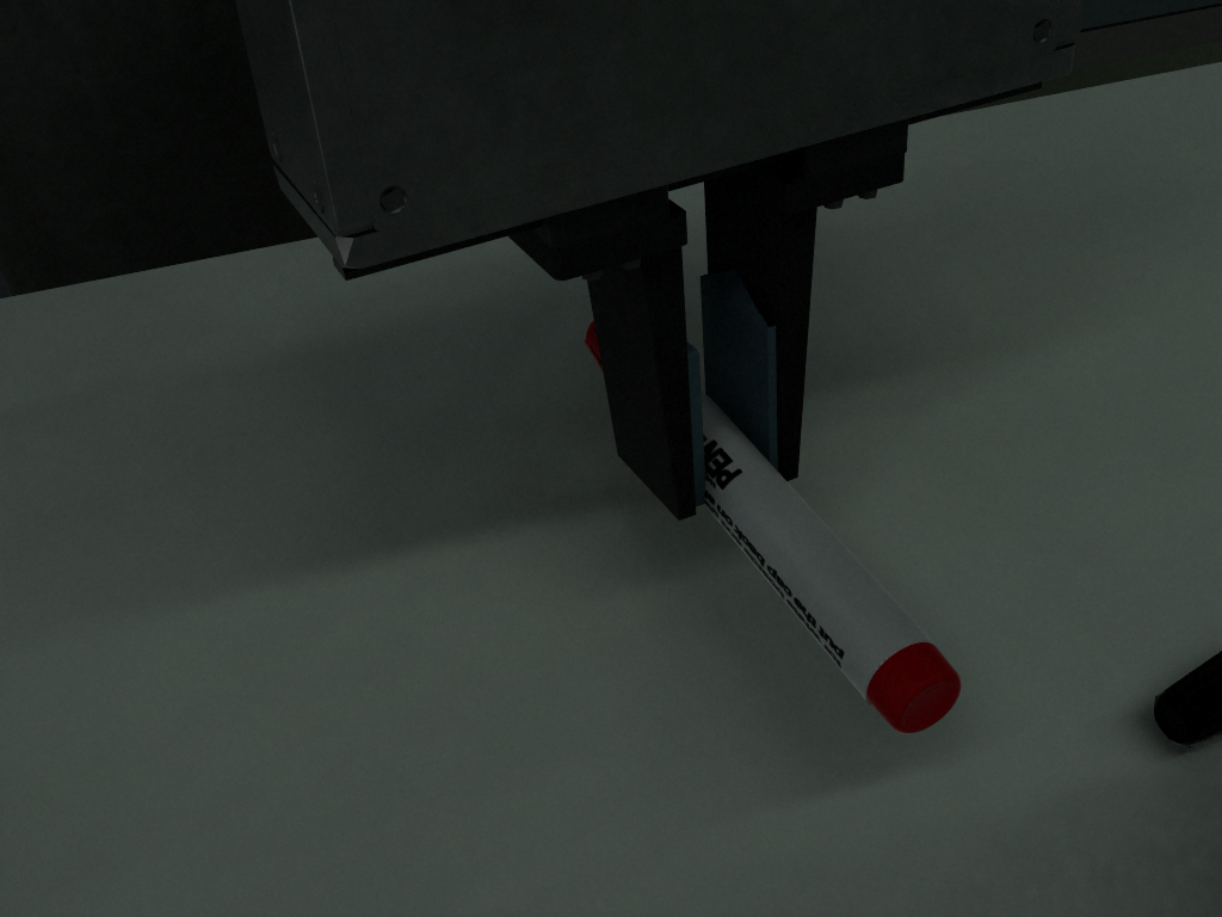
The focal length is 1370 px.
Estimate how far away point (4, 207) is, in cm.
55.5
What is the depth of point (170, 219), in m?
0.56
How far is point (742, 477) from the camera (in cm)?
28.7
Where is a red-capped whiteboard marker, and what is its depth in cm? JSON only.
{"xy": [820, 589], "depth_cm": 26.4}
